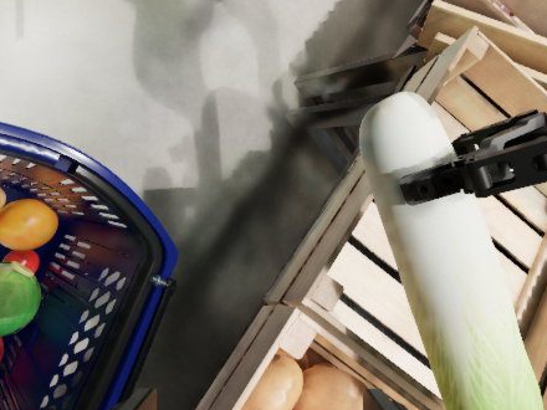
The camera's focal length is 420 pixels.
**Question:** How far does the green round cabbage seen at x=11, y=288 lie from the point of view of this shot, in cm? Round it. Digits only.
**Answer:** 57

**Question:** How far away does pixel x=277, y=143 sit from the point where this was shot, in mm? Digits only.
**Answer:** 1017

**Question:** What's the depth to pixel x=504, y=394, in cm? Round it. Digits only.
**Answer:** 32

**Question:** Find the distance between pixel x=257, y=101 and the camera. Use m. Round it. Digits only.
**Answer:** 0.97

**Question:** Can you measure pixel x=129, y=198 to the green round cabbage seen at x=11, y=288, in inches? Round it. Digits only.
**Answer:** 10

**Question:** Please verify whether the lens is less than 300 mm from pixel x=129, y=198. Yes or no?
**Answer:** no

